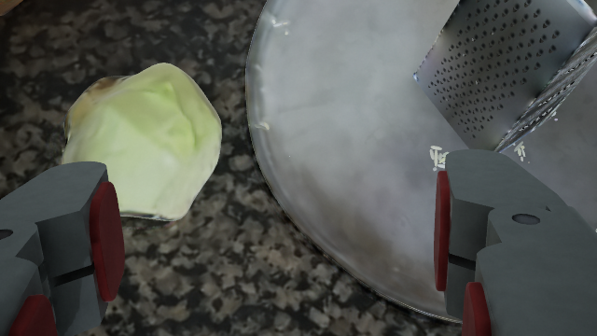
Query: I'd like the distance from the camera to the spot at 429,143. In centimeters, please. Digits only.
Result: 42.1
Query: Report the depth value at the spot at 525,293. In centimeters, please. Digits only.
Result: 9.4
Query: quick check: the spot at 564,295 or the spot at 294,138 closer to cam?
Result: spot at 564,295
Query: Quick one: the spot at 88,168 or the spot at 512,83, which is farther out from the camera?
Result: spot at 512,83
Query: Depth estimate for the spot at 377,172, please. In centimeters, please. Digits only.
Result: 41.5
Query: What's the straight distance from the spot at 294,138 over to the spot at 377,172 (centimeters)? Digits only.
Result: 6.8
